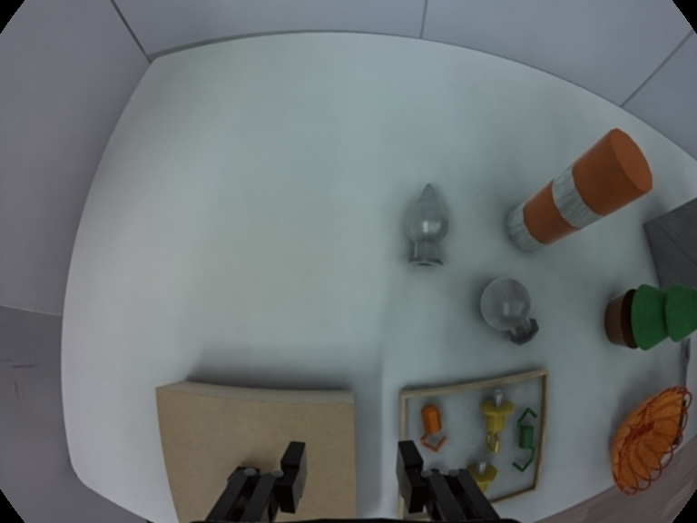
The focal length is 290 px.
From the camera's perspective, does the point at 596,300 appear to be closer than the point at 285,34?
Yes

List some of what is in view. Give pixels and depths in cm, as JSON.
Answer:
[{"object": "container", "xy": [547, 218], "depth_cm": 17.2}, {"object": "grey ball ornament", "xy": [500, 308], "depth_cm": 17.9}, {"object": "orange lid", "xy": [613, 172], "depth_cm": 10.4}, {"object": "orange basket", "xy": [631, 420], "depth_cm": 15.4}, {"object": "grey teardrop ornament", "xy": [432, 231], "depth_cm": 19.6}, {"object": "tree", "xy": [635, 310], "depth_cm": 16.3}]

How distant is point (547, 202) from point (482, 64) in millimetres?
249

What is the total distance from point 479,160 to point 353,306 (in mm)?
184

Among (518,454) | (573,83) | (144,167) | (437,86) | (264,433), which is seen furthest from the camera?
(573,83)

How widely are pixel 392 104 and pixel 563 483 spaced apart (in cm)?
43.3

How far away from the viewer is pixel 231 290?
0.706ft

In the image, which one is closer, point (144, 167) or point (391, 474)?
point (391, 474)

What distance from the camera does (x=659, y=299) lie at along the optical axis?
0.143 meters

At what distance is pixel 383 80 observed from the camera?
0.270 m

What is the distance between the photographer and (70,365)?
19.2cm

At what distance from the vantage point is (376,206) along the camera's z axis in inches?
9.16

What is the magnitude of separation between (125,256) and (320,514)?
0.277 m

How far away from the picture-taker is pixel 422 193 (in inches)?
8.28

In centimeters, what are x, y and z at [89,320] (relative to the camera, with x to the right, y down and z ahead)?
(-26.5, 6.1, 20.4)

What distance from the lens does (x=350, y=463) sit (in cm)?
15.0

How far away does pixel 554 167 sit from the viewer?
0.249 meters

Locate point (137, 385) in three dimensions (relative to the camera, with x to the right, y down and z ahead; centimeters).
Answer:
(-19.1, 11.2, 19.3)
